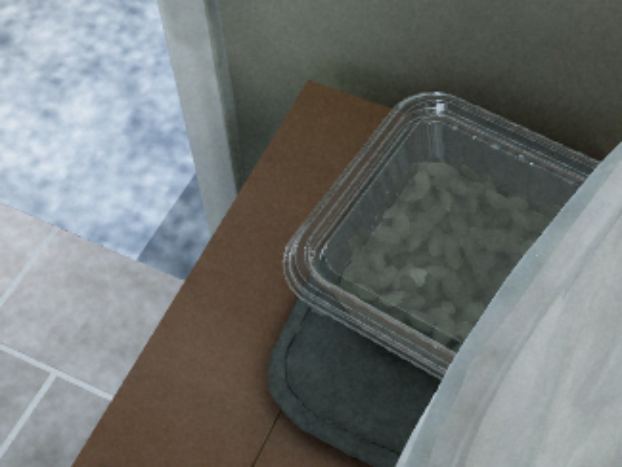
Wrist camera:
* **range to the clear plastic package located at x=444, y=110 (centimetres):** 49.4
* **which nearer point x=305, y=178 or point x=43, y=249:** point x=305, y=178
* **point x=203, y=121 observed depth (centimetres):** 72.9
